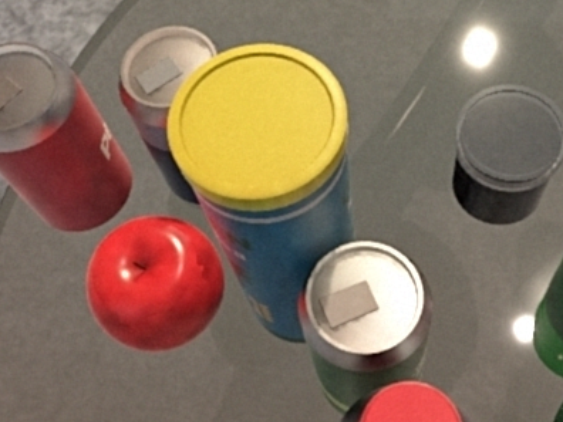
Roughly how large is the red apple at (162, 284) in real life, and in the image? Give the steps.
Real span ≈ 7.2 cm
Edges: (86, 284), (224, 284)
Span in the image = 224 - 86 = 138 px
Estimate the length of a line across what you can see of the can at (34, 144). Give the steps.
Real span ≈ 6.5 cm
Edges: (1, 177), (87, 95)
Span in the image = √((87 - 1)² + (177 - 95)²) = 119 px
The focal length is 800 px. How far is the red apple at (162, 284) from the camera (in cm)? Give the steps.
Distance from the camera = focal length × real span / span in the image = 800 × 7.2 / 138 = 41.7 cm
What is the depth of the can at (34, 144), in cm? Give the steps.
Distance from the camera = focal length × real span / span in the image = 800 × 6.5 / 119 = 43.7 cm
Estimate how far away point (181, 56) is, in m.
0.423
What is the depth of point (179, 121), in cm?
30.2
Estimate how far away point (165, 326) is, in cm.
41.4
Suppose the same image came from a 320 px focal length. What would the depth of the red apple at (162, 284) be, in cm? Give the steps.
Distance from the camera = focal length × real span / span in the image = 320 × 7.2 / 138 = 16.7 cm
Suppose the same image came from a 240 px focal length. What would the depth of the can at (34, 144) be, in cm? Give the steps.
Distance from the camera = focal length × real span / span in the image = 240 × 6.5 / 119 = 13.1 cm
